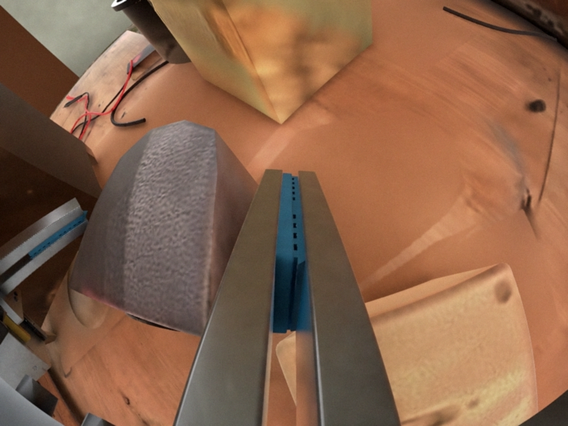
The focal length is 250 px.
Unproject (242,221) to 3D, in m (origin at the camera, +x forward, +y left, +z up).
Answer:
(0.119, 0.020, -0.004)

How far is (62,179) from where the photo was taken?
15.5cm

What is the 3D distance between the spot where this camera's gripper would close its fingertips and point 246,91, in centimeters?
16.4

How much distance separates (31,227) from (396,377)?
208 millimetres

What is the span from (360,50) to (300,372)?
28.4 cm

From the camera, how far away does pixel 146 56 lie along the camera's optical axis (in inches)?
12.41

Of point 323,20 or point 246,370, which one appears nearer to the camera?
point 246,370

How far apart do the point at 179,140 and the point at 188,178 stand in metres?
0.030

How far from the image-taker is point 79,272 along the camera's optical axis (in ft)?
0.335

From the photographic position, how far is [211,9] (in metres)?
0.116

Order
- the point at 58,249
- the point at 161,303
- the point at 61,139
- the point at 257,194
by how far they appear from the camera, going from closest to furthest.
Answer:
the point at 257,194
the point at 161,303
the point at 58,249
the point at 61,139

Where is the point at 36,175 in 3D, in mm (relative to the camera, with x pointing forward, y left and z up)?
(130, 198, 30)

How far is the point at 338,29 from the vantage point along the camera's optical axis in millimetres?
178

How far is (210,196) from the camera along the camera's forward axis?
0.096 metres

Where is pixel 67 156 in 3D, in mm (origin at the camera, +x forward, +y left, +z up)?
(192, 227, 59)

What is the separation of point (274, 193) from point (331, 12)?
7.49 inches

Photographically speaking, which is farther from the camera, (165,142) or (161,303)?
(165,142)

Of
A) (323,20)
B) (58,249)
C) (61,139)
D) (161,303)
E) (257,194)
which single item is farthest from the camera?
(61,139)

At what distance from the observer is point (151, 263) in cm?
9.2

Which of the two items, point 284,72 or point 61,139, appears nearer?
point 284,72

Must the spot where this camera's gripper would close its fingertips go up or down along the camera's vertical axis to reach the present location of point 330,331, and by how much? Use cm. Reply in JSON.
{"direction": "down", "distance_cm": 1.7}

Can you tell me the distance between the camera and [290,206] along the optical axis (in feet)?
0.191

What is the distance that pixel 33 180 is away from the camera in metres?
0.129

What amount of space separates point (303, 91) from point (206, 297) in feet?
0.628

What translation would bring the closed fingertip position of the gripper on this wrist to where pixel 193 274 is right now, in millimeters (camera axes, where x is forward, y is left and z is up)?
(-2, 34, -26)

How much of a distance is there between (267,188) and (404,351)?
0.068 m

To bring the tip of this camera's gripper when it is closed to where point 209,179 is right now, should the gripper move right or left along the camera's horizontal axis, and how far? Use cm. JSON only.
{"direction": "left", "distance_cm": 3.2}
